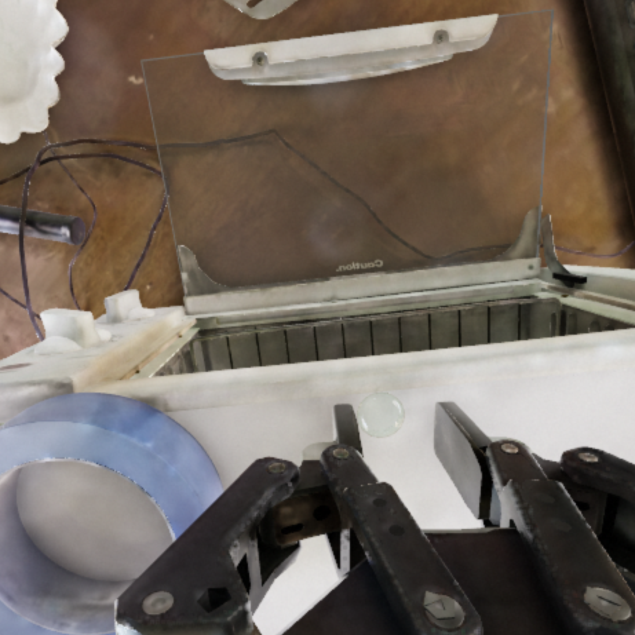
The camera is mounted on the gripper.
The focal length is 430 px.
- Give me the depth of the glass drop seen at <382, 419>. Answer in a sentence.
- Its depth is about 17 cm.
- Give me the depth of point <486, 482>. Answer in a sentence.
- Its depth is about 12 cm.
- Give me the depth of point <281, 508>. Answer in a sentence.
- Its depth is about 11 cm.
- Give me the depth of point <234, 444>. Answer in a sentence.
- Its depth is about 18 cm.
- Give me the depth of point <367, 280>. Answer in a sentence.
- Its depth is about 34 cm.
